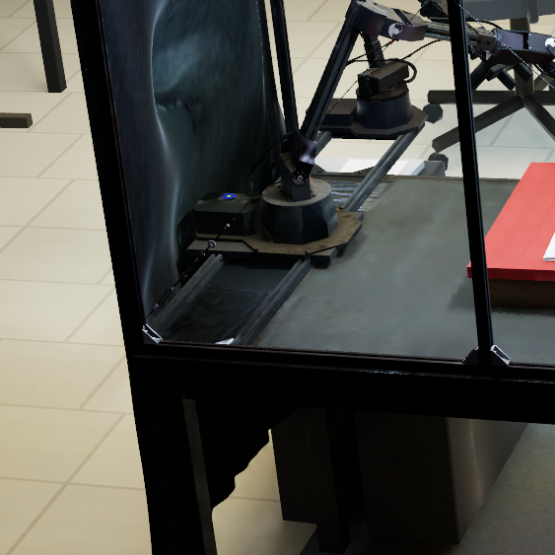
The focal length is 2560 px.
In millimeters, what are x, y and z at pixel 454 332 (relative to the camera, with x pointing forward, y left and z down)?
(4169, -289, 90)

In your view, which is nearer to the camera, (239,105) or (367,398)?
(367,398)

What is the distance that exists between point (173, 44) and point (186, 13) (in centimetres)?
6.2

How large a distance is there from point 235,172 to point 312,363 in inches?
27.86

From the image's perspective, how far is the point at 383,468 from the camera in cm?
499.8

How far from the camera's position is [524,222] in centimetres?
433.2

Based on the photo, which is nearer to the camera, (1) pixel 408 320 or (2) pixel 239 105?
(1) pixel 408 320

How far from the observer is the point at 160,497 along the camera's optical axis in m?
4.410

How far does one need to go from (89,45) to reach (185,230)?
0.684 metres

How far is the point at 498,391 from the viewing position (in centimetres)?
401.4

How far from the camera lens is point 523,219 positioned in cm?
434.3

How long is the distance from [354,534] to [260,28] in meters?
1.054

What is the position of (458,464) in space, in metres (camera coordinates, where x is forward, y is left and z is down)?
(4.986, -0.354, 0.365)

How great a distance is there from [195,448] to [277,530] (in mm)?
885

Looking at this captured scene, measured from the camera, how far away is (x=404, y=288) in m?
4.344

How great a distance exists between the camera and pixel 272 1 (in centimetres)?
471.0

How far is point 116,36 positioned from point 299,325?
57.1 centimetres

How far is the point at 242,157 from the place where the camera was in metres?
4.742

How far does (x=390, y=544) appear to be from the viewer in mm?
5053

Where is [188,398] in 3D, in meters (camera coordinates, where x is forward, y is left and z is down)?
(4.263, 0.148, 0.202)
